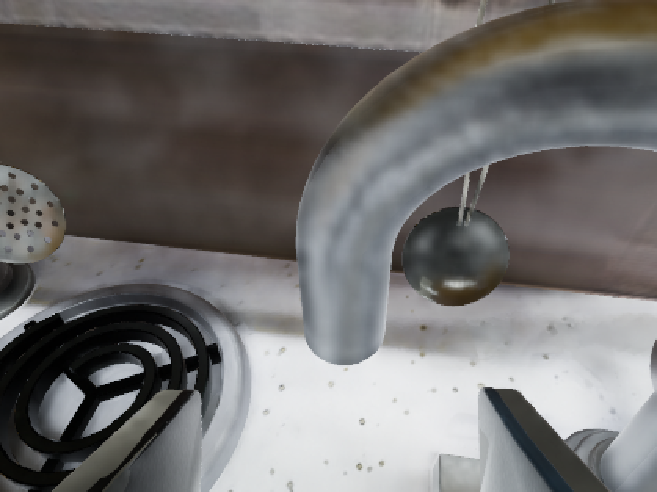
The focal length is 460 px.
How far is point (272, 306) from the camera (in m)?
0.26
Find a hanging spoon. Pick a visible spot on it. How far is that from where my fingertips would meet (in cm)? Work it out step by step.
Where the fingertips would meet: pixel (339, 448), depth ≈ 7.9 cm
Hanging spoon: pixel (472, 262), depth ≈ 18.5 cm
Ahead = object depth − fingertip depth = 18.5 − 7.9 = 10.6 cm
Right of the fingertips ≈ 5.1 cm
Down from the fingertips ≈ -2.1 cm
Straight-line distance = √(ahead² + right² + down²) = √(10.6² + 5.1² + (-2.1)²) = 11.9 cm
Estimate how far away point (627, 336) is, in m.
0.25
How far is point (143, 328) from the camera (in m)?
0.22
